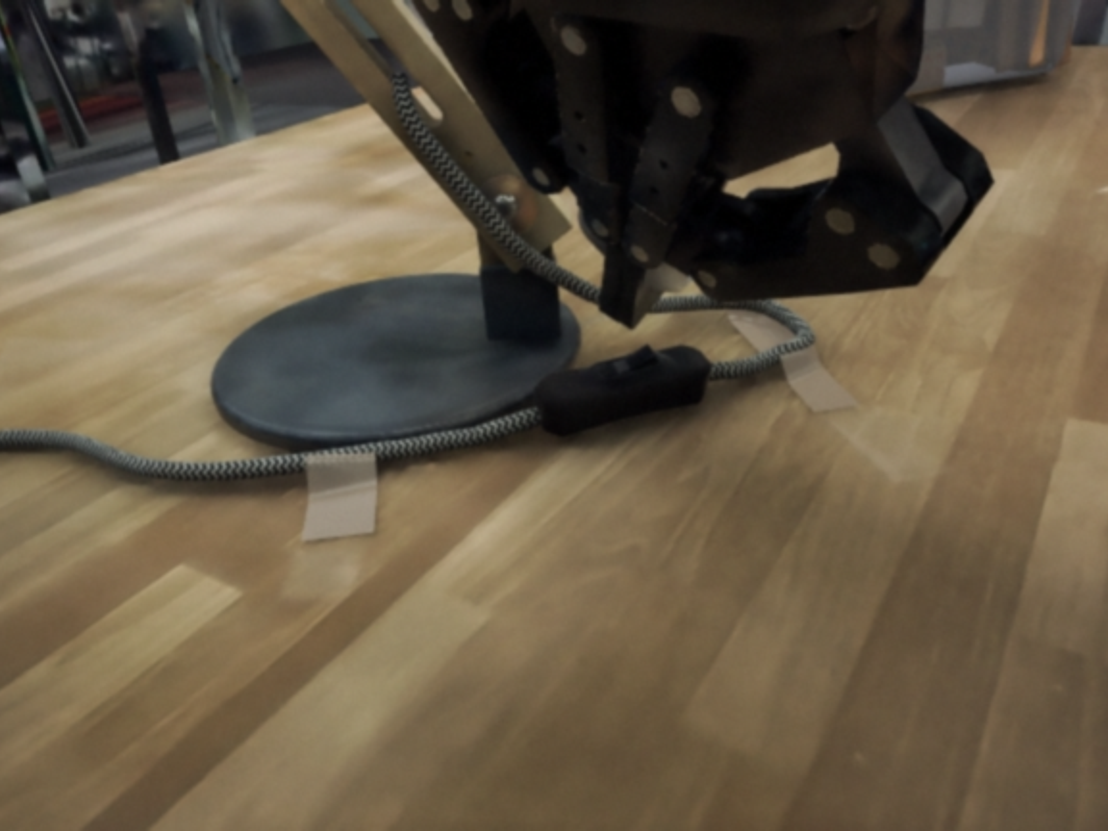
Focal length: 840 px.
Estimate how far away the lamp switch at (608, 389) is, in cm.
29.1
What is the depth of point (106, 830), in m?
0.170
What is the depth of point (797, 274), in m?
0.170
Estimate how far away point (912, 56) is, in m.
0.138
